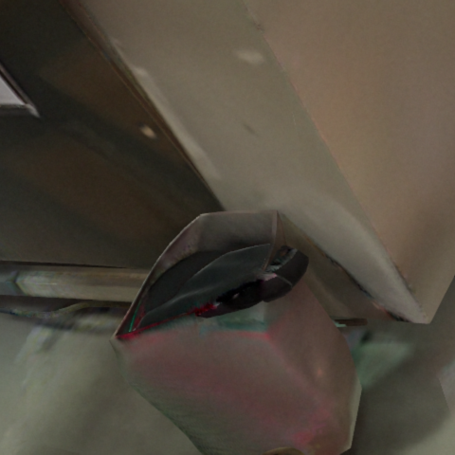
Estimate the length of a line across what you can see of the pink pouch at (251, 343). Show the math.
Actual size ≈ 19.6 cm
Opposite edges: (145, 399), (322, 307)
Apparent size = √((322 − 145)² + (399 − 307)²) = 199 px
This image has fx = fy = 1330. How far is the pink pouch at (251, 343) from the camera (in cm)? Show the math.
Distance from the camera = focal length × actual size ÷ apparent size = 1330 × 19.6 ÷ 199 = 131.0 cm
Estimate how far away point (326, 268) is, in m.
1.320
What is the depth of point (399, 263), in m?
1.268
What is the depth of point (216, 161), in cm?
125.7
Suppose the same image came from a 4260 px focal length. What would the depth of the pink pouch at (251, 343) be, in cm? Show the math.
Distance from the camera = focal length × actual size ÷ apparent size = 4260 × 19.6 ÷ 199 = 419.6 cm
